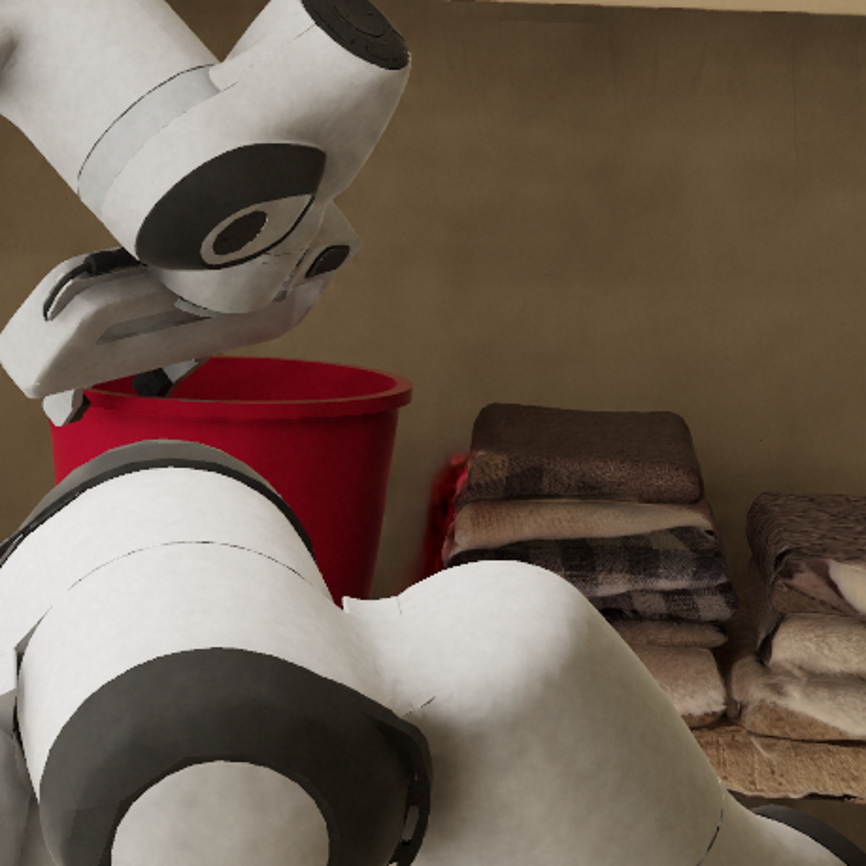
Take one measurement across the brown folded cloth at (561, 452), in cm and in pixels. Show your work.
Real span ≈ 12.6 cm
Endpoints: (469, 450), (695, 456)
Span in pixels = √((695 − 469)² + (456 − 450)²) = 226 px
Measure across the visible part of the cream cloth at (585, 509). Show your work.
Real span ≈ 14.3 cm
Endpoints: (454, 505), (709, 514)
Span in pixels = √((709 − 454)² + (514 − 505)²) = 255 px
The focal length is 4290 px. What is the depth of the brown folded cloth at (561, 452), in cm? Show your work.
Depth = focal length × real span ÷ span in pixels = 4290 × 12.6 ÷ 226 = 239.2 cm
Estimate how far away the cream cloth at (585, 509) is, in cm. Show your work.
Depth = focal length × real span ÷ span in pixels = 4290 × 14.3 ÷ 255 = 240.6 cm
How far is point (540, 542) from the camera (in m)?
2.328
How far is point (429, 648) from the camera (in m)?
1.378
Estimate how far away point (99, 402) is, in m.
2.296
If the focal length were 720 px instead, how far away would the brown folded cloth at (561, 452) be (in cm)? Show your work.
Depth = focal length × real span ÷ span in pixels = 720 × 12.6 ÷ 226 = 40.1 cm
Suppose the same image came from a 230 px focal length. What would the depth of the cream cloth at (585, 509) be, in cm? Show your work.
Depth = focal length × real span ÷ span in pixels = 230 × 14.3 ÷ 255 = 12.9 cm
